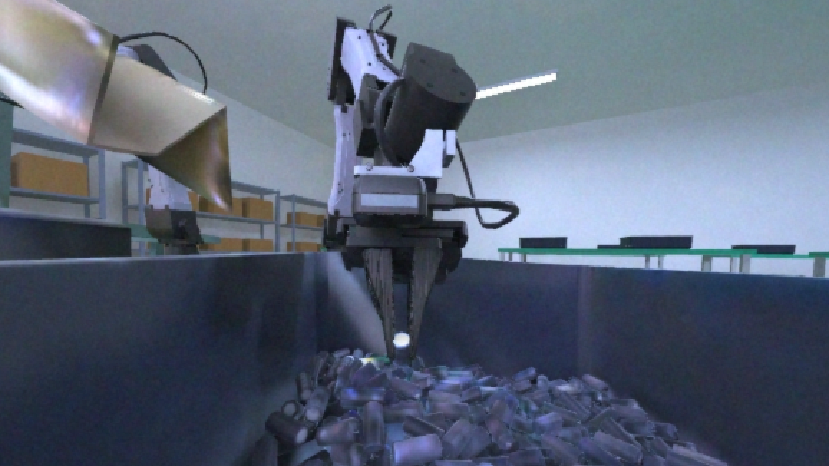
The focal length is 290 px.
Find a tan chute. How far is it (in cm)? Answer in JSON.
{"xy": [129, 119], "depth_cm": 13.6}
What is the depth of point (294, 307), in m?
0.267
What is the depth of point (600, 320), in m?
0.346
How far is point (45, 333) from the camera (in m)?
0.073
